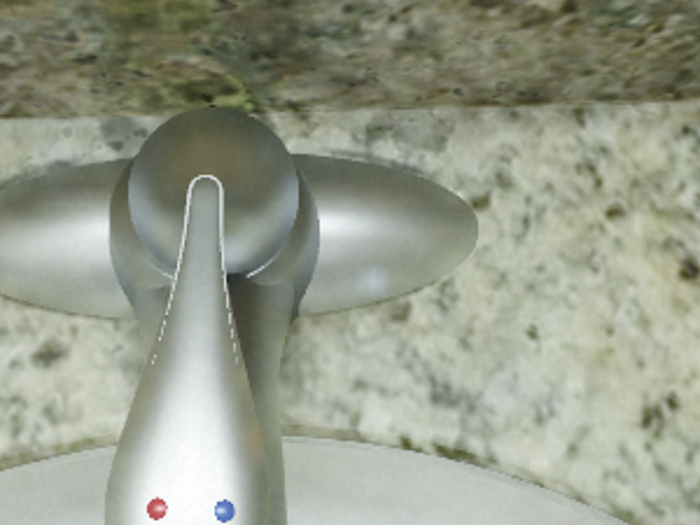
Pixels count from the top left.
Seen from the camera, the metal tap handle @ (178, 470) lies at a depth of 15.2 centimetres.
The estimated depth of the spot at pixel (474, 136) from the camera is 31.5 centimetres.
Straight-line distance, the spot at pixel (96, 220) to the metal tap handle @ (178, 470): 13.3 centimetres.
